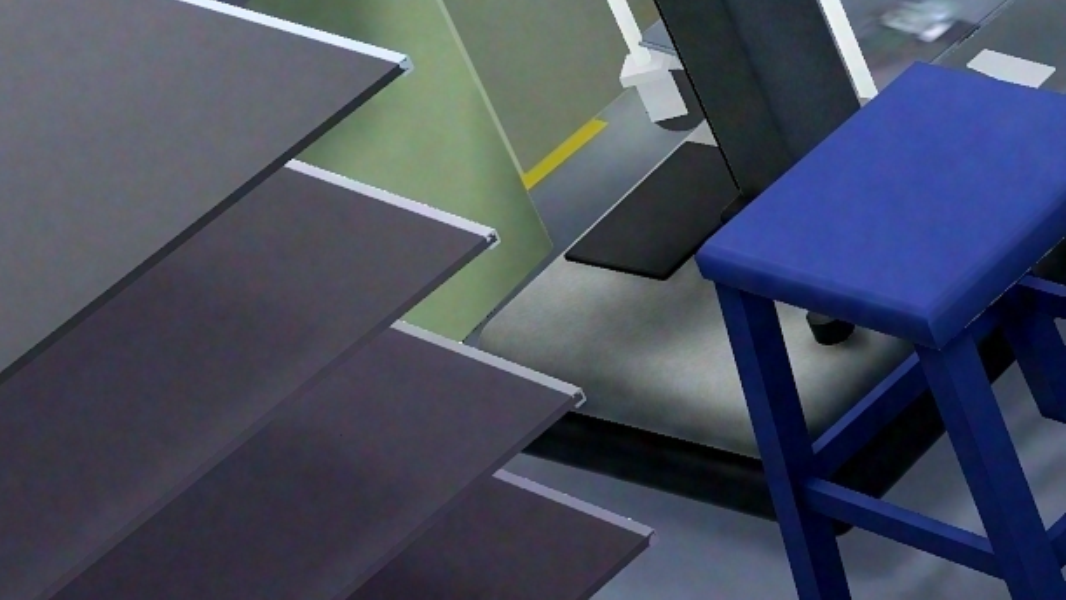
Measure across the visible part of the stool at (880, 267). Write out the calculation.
True size ≈ 39.3 cm
Edge pixels: (880, 92), (880, 535)
Size in pixels = 535 - 92 = 443 px
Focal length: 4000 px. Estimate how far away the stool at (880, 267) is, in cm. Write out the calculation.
Distance = focal length × true size / size in pixels = 4000 × 39.3 / 443 = 354.9 cm
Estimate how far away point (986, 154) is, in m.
3.427
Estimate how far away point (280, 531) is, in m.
3.003
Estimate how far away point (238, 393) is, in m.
2.874
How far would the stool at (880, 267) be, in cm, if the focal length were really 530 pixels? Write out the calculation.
Distance = focal length × true size / size in pixels = 530 × 39.3 / 443 = 47.0 cm
